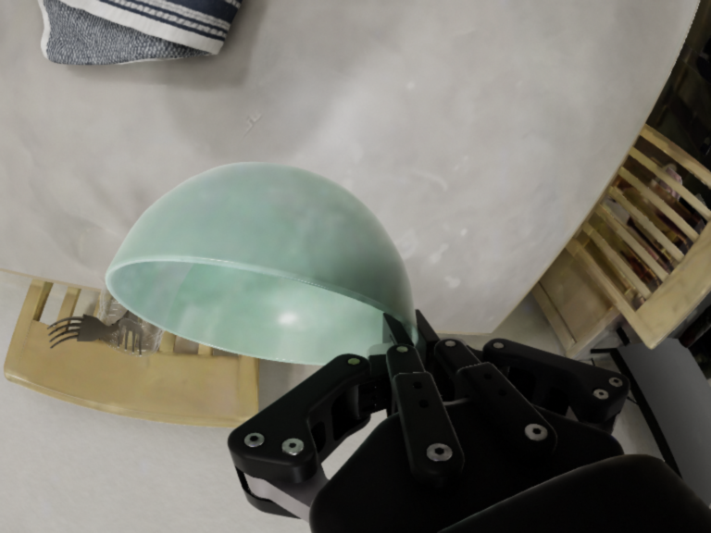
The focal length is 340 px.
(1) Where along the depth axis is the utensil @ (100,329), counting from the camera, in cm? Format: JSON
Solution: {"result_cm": 23.3}
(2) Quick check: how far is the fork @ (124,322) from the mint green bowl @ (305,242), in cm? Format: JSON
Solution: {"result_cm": 22.6}
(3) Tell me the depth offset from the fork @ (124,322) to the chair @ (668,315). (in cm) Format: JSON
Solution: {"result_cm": 31.3}
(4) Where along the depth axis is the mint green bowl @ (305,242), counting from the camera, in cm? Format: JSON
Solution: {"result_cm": 9.8}
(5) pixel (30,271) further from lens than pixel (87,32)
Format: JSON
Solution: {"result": true}
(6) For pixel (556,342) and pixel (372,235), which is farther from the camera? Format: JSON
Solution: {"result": "pixel (556,342)"}
